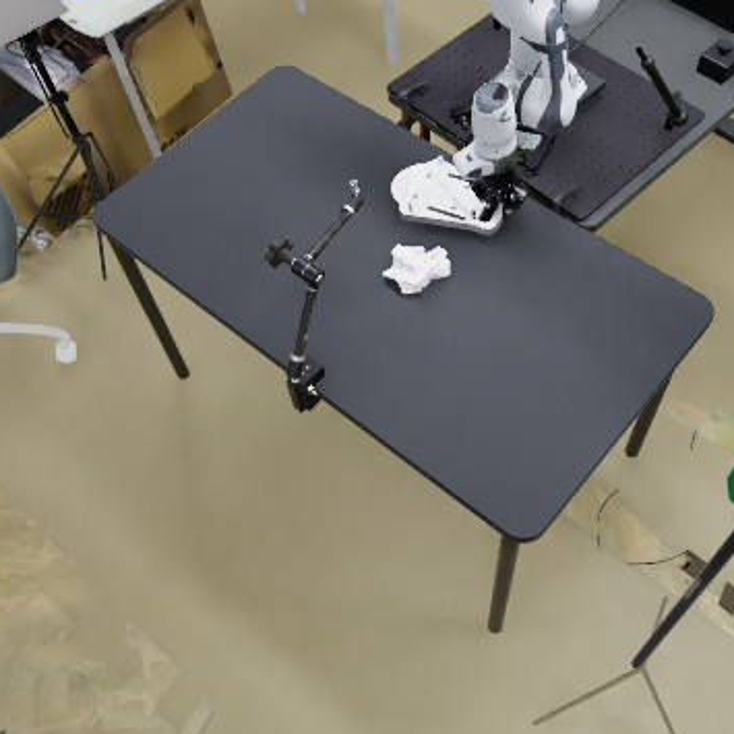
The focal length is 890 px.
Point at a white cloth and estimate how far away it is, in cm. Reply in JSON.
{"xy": [429, 267], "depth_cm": 191.4}
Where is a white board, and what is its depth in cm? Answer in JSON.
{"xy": [449, 203], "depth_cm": 203.1}
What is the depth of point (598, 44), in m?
2.345
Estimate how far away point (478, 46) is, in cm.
235.1
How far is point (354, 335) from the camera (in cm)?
188.9
